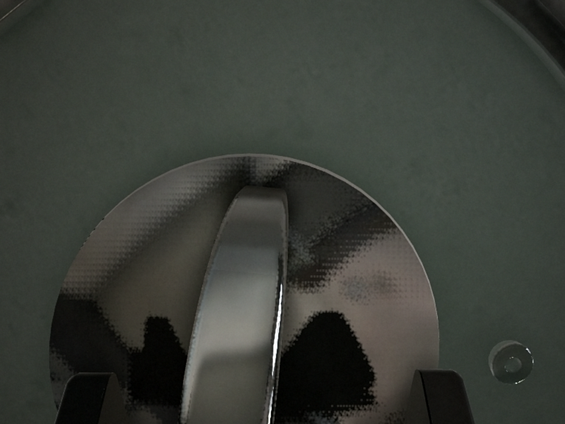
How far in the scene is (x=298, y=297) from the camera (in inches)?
4.51

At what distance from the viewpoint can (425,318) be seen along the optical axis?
0.119 meters

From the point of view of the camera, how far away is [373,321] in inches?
4.59

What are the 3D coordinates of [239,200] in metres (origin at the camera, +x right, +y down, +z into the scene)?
(-0.007, -0.002, 0.101)

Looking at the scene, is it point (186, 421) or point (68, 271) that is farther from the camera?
point (68, 271)

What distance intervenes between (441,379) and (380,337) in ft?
0.083

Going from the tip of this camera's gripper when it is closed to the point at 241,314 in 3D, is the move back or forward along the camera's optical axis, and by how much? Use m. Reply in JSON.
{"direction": "back", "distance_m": 0.018}

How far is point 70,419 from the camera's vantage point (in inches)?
3.45

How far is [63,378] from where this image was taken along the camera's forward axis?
119 millimetres

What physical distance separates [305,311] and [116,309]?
0.112 feet

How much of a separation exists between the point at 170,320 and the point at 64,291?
0.020 metres

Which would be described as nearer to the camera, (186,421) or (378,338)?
(186,421)

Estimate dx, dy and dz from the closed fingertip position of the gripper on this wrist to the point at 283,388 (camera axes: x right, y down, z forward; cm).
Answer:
(0.2, 0.3, 1.3)

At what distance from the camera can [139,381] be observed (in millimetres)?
117

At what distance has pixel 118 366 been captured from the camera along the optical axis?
4.61 inches

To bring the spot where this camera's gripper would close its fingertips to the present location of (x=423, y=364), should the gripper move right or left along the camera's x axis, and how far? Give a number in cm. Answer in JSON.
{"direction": "right", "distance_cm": 2.9}

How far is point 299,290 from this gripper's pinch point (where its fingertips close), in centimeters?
1.9

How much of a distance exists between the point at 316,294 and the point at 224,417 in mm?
36

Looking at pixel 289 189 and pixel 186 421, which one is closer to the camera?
pixel 186 421

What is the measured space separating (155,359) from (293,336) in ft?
0.083

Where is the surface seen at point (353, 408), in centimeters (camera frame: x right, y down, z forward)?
(1.3, 3.7, 11.9)

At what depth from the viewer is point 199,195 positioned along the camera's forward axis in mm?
113

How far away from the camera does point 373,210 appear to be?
0.115 m

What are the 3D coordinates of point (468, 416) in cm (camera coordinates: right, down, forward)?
(2.6, 2.8, 8.8)
